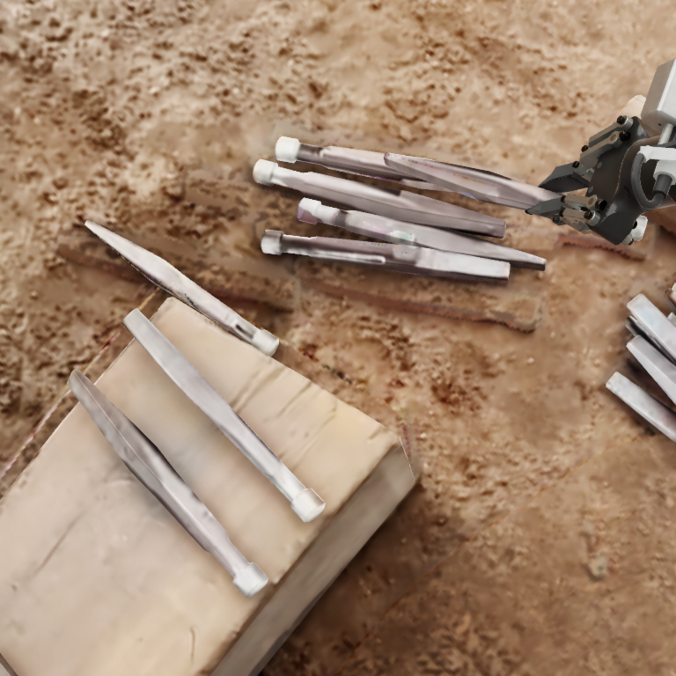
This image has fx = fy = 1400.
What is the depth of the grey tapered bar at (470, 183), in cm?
111.0
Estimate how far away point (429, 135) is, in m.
1.195
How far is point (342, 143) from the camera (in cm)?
120.3
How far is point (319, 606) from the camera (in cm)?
108.5
